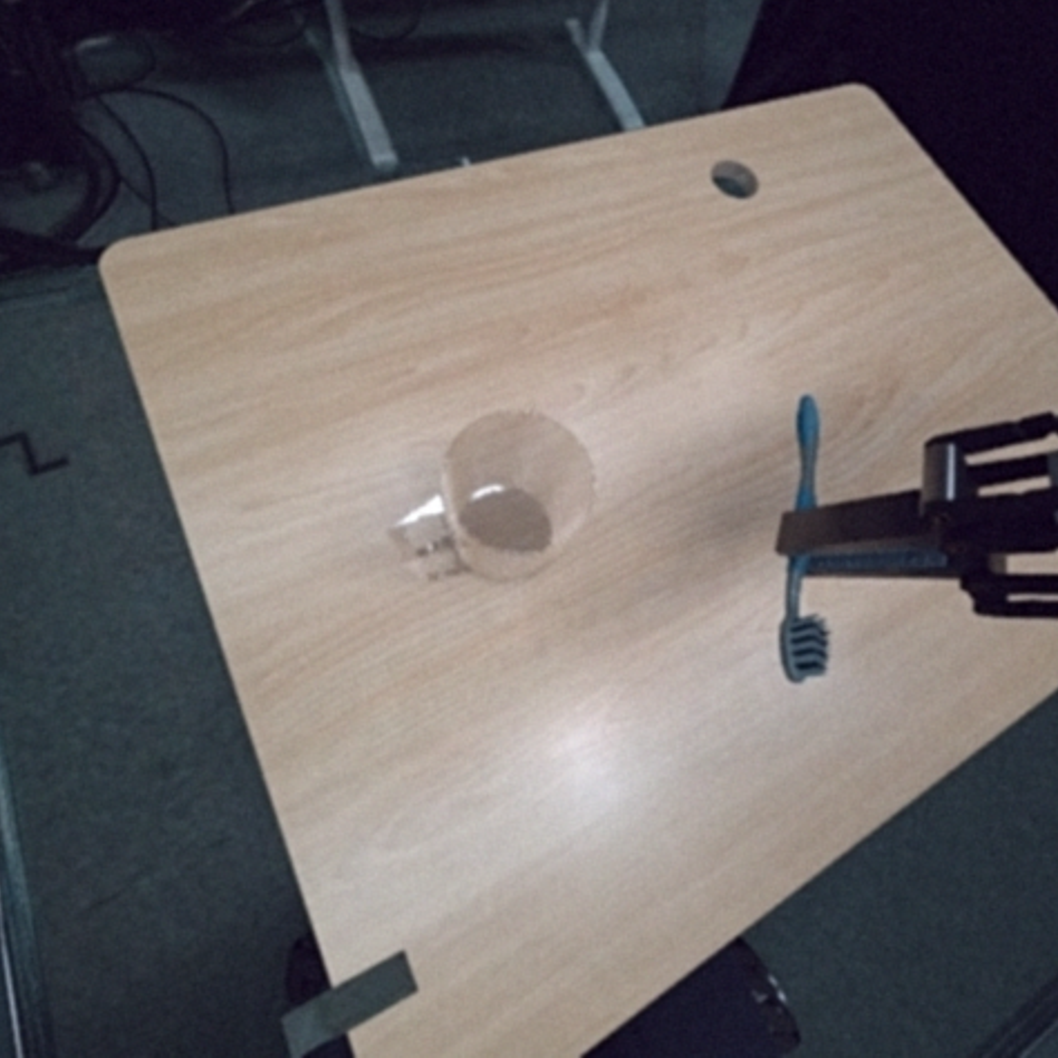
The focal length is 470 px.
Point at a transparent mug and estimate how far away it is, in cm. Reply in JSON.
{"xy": [489, 498], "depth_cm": 32.7}
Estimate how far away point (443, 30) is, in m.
1.415
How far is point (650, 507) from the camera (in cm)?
34.7
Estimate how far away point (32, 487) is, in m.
0.874
